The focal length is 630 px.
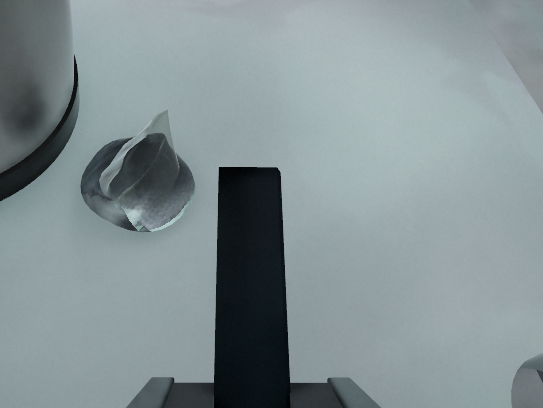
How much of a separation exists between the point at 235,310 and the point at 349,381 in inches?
0.93

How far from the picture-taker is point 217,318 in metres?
0.11

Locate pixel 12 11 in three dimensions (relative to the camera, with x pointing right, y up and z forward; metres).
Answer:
(-0.101, 0.075, 0.238)

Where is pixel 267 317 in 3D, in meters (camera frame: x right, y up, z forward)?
(-0.001, -0.020, 0.113)

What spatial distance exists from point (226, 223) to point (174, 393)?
3.4 cm

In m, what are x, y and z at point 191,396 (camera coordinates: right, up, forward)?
(-0.013, -0.032, 0.104)

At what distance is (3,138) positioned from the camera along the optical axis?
0.28m

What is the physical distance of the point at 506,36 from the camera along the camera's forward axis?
1721 millimetres

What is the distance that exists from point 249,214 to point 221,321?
0.075 feet

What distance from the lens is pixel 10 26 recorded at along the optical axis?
0.24 meters

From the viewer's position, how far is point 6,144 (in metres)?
0.28

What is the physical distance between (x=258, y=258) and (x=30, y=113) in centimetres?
20.2

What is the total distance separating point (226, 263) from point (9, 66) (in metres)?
0.18

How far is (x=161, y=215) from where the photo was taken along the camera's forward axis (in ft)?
1.04

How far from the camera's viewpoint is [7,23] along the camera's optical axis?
23.8 centimetres

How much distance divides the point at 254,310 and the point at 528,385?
120.8cm

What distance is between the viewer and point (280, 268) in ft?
0.39

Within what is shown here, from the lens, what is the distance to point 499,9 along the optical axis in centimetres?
178.0
